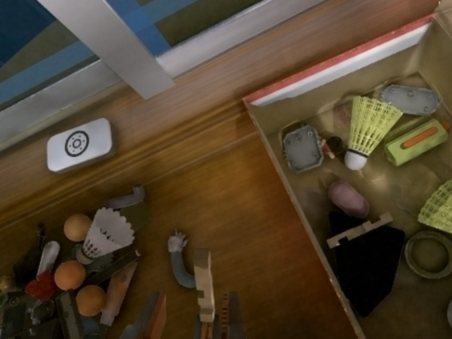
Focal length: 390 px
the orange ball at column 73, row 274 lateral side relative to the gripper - Left
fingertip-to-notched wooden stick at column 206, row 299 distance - 6.5 centimeters
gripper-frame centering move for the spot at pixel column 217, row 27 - Right: 0.2 centimeters, up: 19.4 centimeters
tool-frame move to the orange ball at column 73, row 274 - Left: 19.0 centimeters, down: 11.8 centimeters, forward: 31.0 centimeters
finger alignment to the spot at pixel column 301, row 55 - Right: 10.2 centimeters, up: 16.4 centimeters
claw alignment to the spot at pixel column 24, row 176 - Left: 26.1 centimeters, up: 1.0 centimeters
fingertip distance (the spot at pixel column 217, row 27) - 33.7 centimeters
